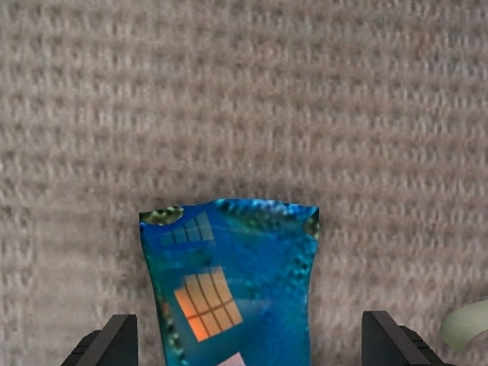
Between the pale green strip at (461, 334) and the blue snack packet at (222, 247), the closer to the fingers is the blue snack packet.
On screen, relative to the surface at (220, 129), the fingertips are lower.
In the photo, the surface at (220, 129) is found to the left of the gripper.
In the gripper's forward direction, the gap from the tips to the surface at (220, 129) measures 2.6 cm.
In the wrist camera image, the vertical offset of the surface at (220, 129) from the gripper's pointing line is 7.0 cm up.
